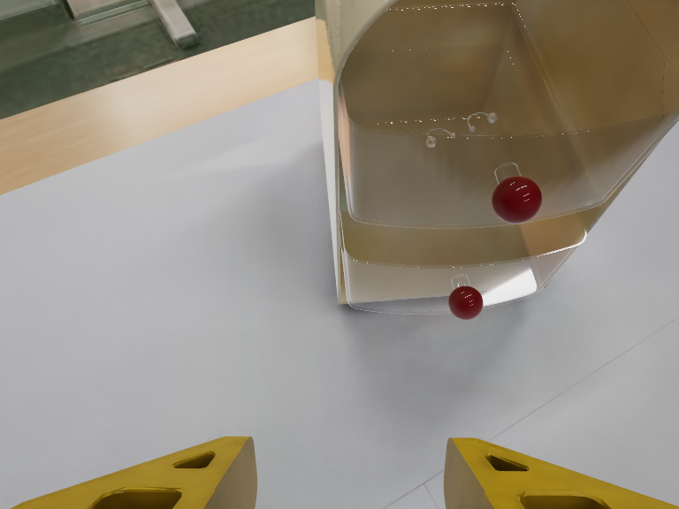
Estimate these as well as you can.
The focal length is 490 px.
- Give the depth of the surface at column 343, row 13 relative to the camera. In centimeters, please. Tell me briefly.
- The estimated depth of the surface at column 343, row 13 from the camera is 14.7 centimeters.
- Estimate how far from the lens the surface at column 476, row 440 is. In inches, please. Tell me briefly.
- The camera sees the surface at column 476, row 440 at a depth of 3.4 inches.
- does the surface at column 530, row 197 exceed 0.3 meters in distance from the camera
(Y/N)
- N
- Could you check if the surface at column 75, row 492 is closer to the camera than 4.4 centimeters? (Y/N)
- N
